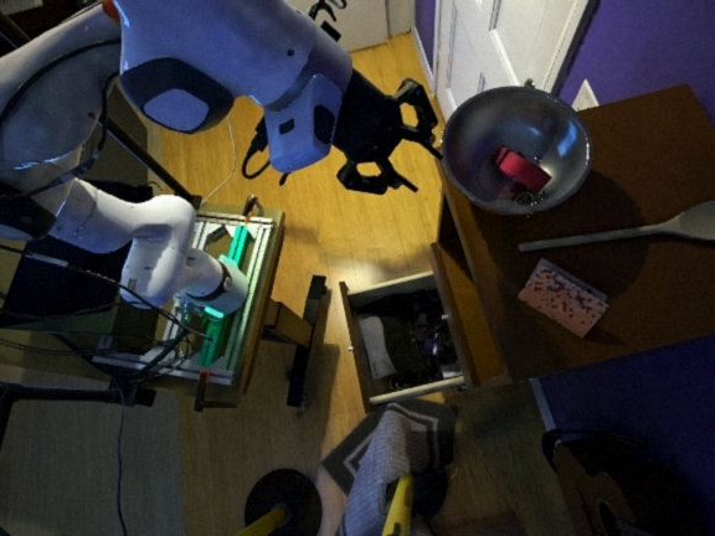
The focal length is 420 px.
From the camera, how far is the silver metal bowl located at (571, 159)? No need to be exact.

Maybe 0.57 m.

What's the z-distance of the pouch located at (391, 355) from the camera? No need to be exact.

Maybe 1.16 m.

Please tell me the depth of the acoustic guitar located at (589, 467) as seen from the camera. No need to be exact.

The camera is 1.08 m from the acoustic guitar located at (589, 467).

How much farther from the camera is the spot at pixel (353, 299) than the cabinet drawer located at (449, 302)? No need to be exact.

That's about 0.24 m.

